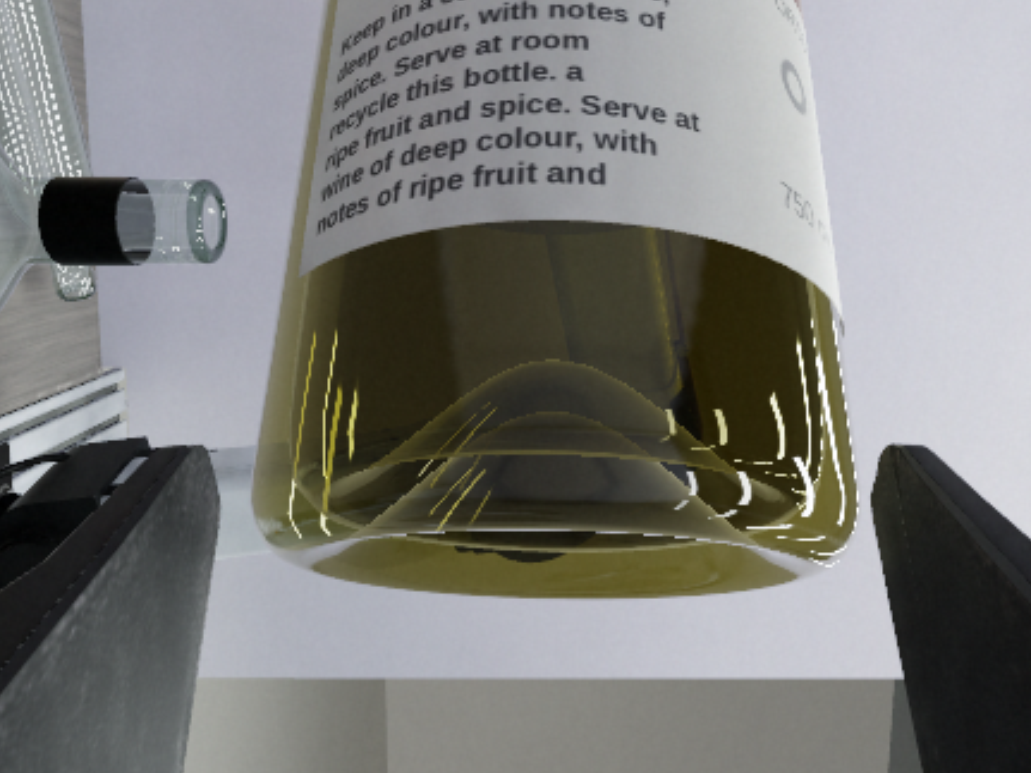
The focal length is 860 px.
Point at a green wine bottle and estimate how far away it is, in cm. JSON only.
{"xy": [465, 324], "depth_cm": 7.9}
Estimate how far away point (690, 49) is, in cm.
9.3
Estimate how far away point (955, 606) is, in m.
0.096
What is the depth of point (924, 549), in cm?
10.3
